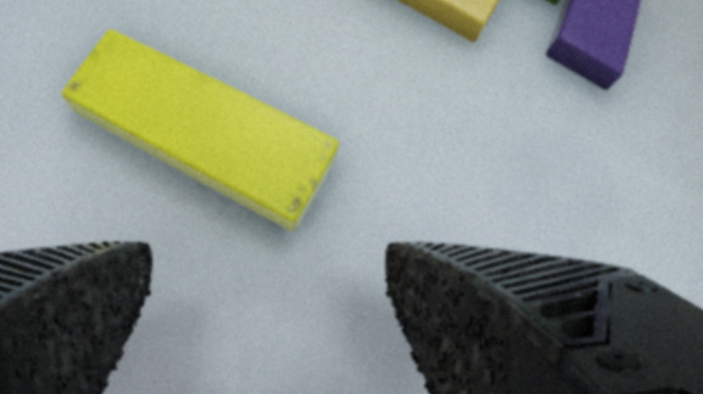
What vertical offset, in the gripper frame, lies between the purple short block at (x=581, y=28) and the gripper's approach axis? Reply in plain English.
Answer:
Looking through the wrist camera, the vertical separation between the gripper's forward line and the purple short block at (x=581, y=28) is 65 millimeters up.
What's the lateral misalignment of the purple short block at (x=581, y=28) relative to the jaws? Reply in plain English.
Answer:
To line the gripper up with the purple short block at (x=581, y=28), it needs to move 116 millimeters right.
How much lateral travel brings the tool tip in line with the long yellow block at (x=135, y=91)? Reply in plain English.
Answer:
The left/right gap between the gripper fingers and the long yellow block at (x=135, y=91) measures 46 millimeters left.
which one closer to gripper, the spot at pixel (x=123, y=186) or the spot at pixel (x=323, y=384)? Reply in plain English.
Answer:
Comparing distances from the fingertips to the spot at pixel (x=123, y=186) and to the spot at pixel (x=323, y=384), the shorter one belongs to the spot at pixel (x=323, y=384).
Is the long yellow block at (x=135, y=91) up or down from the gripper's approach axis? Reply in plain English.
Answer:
In the tool frame, pointing straight at the long yellow block at (x=135, y=91) requires the gripper to move up.
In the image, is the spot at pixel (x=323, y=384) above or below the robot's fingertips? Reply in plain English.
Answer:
In the image, the spot at pixel (x=323, y=384) is below the robot's fingertips.
